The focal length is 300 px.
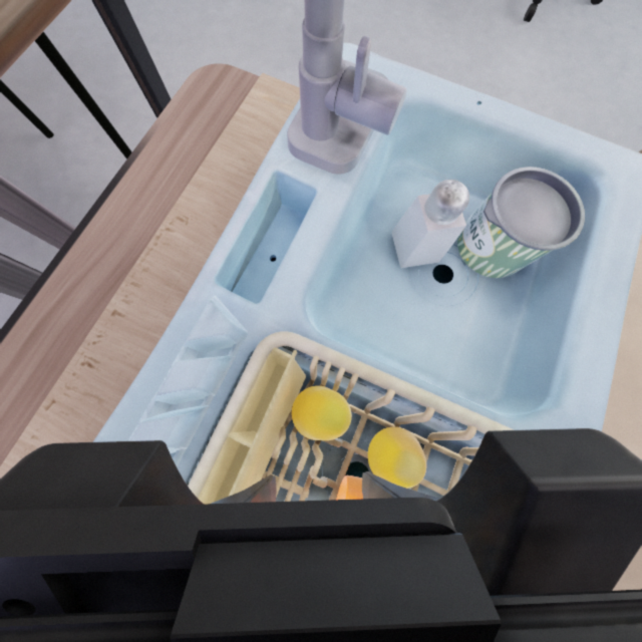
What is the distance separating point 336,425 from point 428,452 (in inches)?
3.80

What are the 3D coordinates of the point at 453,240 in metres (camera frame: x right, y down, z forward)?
(0.099, -0.060, 0.226)

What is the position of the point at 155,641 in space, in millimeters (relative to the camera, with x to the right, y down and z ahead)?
(-17, 32, 30)

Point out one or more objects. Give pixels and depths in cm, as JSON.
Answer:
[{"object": "salt shaker", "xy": [427, 223], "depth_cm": 20.7}, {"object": "yellow dish rack", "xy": [262, 433], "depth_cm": 17.1}, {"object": "yellow toy food", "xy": [311, 405], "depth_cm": 17.5}]

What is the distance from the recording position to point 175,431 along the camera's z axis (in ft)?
0.513

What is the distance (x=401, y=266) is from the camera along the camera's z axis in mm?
256

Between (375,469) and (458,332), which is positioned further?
(458,332)

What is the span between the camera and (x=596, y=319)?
0.197 m

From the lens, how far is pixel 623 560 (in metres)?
0.045

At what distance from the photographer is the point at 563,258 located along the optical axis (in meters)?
0.236

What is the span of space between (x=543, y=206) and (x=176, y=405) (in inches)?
11.13

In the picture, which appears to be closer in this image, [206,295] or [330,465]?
[206,295]

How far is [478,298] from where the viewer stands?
0.839ft

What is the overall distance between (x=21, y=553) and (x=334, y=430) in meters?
0.143

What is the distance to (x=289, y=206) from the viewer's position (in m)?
0.249

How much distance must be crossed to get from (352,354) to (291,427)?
0.269ft

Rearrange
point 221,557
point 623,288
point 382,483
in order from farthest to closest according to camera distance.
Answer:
point 623,288 → point 382,483 → point 221,557

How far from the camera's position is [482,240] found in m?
0.233
